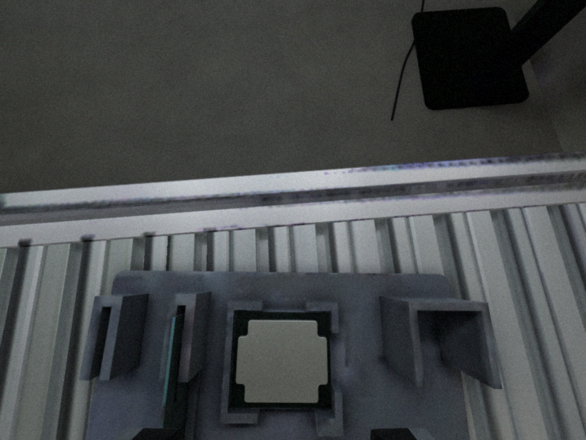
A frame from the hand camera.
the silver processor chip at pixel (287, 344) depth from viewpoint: 0.133 m
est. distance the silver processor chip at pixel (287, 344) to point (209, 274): 0.064 m
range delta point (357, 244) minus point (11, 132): -0.928 m
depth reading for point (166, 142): 1.090 m
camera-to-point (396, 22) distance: 1.266 m
